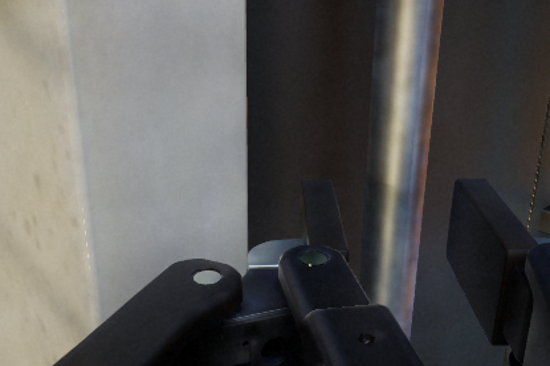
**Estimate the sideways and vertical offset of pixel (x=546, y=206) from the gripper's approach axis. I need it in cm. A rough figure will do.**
right 10 cm and down 6 cm

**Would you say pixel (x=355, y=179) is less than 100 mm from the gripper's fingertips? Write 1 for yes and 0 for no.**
1

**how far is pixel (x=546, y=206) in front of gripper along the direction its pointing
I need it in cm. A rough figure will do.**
13 cm

